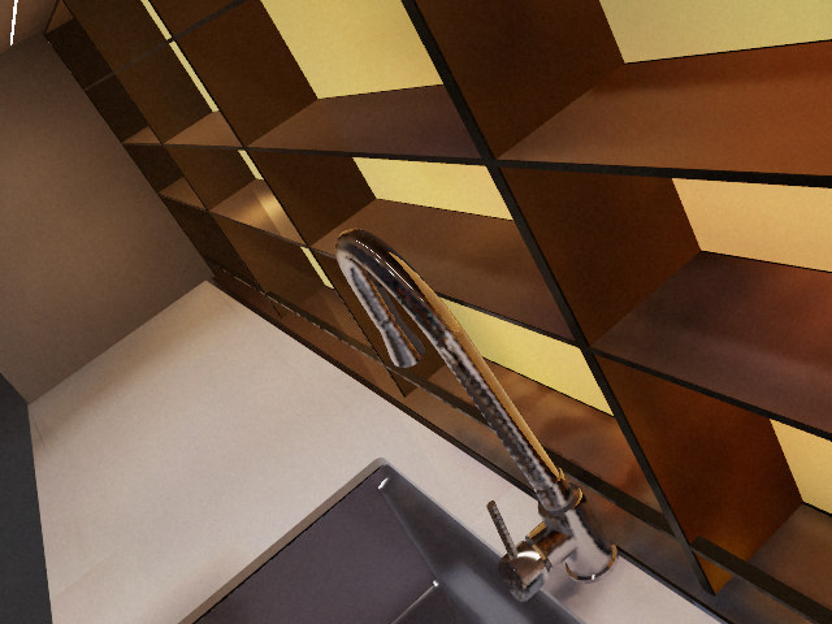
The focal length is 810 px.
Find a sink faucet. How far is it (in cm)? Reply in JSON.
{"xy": [570, 515], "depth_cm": 71.6}
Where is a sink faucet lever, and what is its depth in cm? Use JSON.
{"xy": [524, 562], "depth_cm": 71.6}
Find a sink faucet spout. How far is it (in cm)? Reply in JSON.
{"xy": [376, 265], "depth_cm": 64.4}
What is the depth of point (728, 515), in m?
0.664
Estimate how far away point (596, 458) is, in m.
0.884
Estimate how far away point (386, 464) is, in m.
1.096
